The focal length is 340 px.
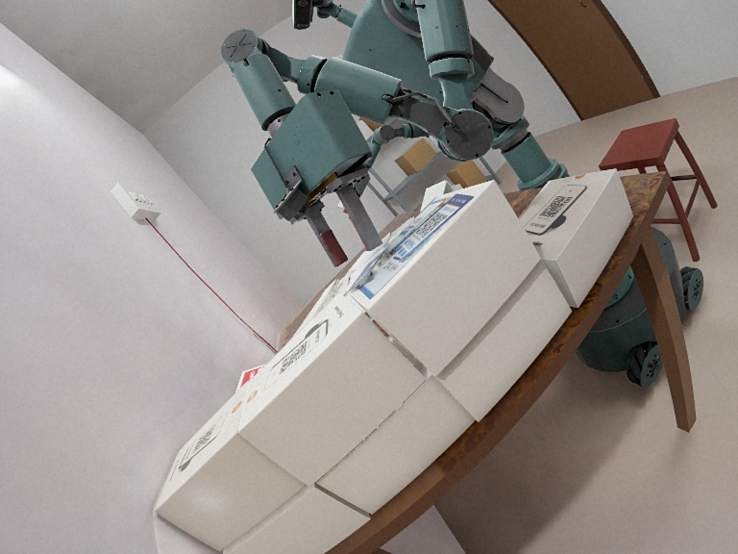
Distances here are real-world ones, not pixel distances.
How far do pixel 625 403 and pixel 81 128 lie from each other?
7.488 feet

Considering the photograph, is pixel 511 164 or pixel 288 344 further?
pixel 511 164

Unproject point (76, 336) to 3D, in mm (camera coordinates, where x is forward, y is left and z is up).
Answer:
(362, 419, -85)

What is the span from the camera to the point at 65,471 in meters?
0.201

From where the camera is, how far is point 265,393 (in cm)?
30.3

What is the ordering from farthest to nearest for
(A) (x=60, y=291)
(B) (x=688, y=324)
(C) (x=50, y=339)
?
1. (B) (x=688, y=324)
2. (A) (x=60, y=291)
3. (C) (x=50, y=339)

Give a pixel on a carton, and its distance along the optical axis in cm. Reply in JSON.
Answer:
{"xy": [495, 350], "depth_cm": 31.7}

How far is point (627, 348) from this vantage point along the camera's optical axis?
0.791 m

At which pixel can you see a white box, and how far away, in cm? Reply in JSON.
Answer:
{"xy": [227, 503], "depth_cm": 27.8}

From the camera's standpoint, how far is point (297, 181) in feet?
1.094

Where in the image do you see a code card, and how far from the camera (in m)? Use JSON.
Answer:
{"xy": [402, 249], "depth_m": 0.331}

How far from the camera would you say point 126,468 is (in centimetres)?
27.8

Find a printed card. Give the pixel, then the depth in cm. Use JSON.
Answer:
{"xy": [368, 286], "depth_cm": 32.8}

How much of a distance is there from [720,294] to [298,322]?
5.207 feet

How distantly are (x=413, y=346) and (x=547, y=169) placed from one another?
723mm

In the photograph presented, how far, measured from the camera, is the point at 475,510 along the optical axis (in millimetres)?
930

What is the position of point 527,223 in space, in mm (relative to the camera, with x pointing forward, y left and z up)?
(406, -203, 68)

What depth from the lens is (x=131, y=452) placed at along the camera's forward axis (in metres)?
0.305

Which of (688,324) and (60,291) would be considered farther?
(688,324)

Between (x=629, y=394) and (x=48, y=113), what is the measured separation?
218.6 centimetres

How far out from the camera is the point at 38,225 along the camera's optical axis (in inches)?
16.46
